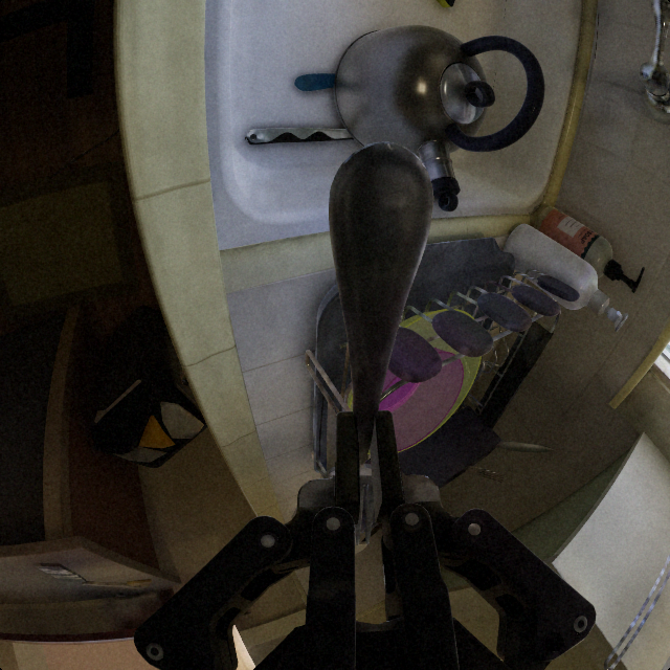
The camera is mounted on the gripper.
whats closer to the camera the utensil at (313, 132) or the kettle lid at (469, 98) The closer one is the kettle lid.
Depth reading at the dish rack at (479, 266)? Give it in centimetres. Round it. That's 38 centimeters.
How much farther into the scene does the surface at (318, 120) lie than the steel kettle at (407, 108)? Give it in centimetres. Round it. Around 8 centimeters deeper.
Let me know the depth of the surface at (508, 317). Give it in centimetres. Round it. It's roughly 27 centimeters from the lens.
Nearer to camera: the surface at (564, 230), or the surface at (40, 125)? Going with the surface at (564, 230).
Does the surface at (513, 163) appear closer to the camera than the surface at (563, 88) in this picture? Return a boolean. False
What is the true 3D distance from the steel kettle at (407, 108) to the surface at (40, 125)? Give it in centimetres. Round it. I get 109 centimeters.
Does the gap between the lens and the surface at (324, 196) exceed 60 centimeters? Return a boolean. False
